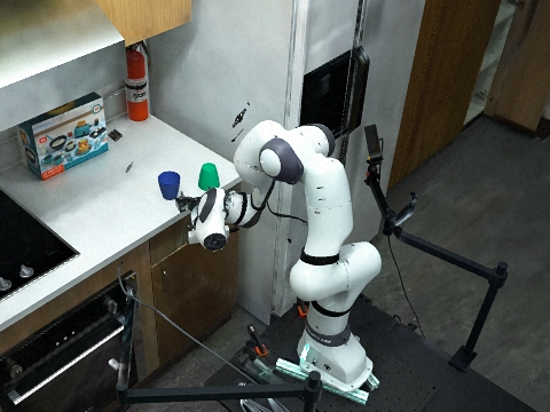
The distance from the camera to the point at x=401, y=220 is 2.0 metres.
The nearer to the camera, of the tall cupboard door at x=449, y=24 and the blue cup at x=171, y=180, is the blue cup.
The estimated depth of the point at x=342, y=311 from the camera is 1.7 metres.
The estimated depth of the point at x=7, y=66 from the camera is 1.5 metres.
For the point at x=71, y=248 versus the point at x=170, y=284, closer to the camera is the point at x=71, y=248.
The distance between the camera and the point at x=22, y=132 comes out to 2.2 metres.
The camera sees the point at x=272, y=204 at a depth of 2.5 metres.
